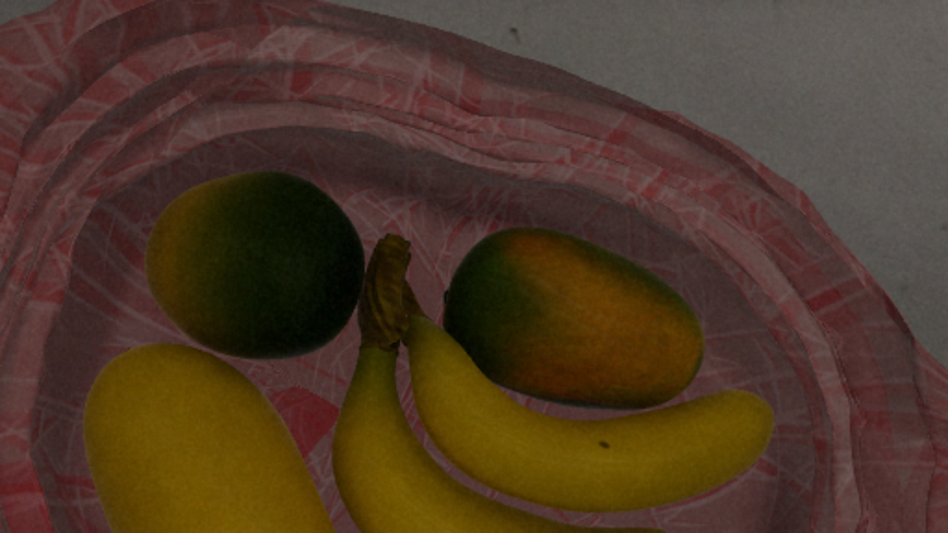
estimated width of the green mango at pixel <291, 254> = 8 cm
the green mango at pixel <291, 254> range from camera = 28 cm
